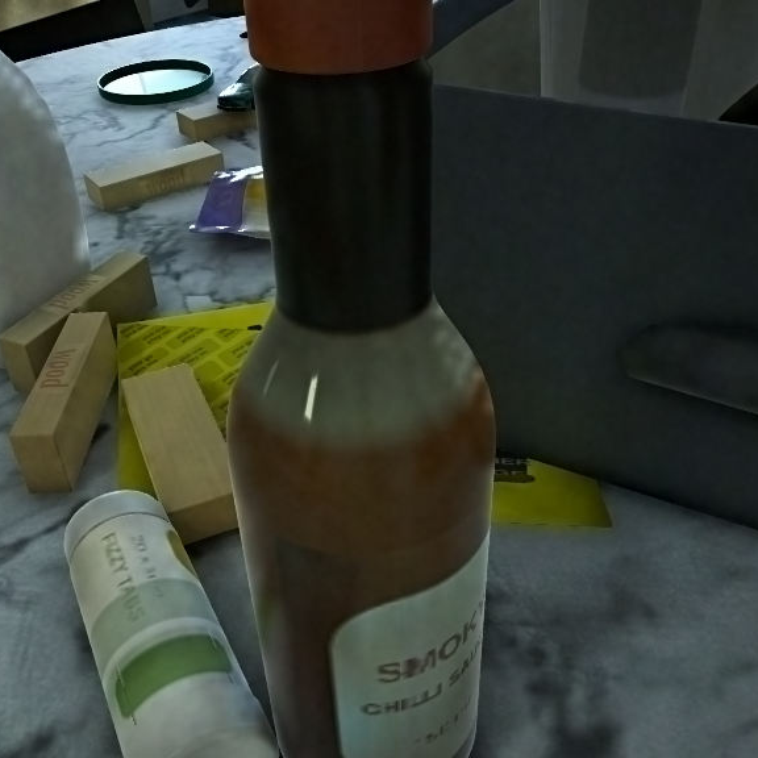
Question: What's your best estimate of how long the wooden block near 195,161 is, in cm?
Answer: 7.8

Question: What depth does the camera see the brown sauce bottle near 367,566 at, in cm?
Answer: 13.7

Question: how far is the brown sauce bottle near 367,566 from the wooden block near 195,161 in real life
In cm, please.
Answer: 38.1

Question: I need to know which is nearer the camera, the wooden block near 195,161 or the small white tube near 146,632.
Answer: small white tube

